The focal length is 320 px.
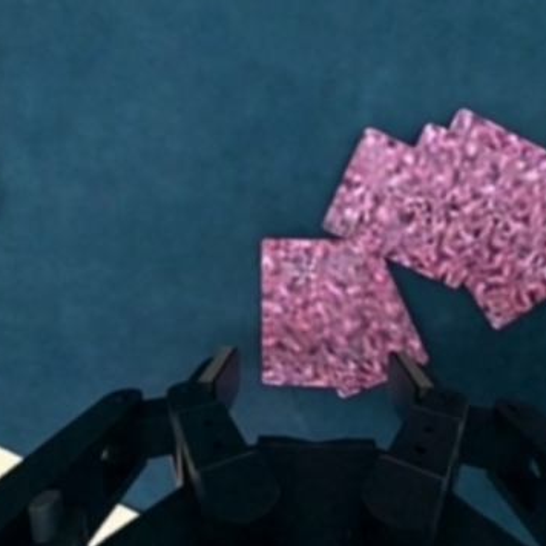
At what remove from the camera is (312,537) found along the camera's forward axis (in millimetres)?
55

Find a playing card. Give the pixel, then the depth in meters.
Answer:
(307, 316), 0.185 meters

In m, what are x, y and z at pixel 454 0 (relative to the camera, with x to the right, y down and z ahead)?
(0.098, -0.142, 0.166)

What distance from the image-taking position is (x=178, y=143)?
185 mm

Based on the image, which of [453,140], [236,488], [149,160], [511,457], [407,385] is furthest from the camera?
[149,160]

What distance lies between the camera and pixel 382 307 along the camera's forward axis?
0.180 meters

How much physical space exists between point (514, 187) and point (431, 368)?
112mm

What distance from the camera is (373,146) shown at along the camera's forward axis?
6.56 inches

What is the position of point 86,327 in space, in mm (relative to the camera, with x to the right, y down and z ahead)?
(-108, 33, 201)

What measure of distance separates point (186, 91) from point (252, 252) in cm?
9.3

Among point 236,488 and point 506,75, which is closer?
point 236,488

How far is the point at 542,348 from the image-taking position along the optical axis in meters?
0.181

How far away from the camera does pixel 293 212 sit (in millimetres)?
184

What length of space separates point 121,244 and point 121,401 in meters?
0.113

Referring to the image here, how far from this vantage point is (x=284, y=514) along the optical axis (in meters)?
0.059

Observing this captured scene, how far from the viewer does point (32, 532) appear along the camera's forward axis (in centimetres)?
6.5

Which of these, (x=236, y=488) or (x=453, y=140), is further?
(x=453, y=140)

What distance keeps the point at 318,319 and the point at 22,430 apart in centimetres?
19.5
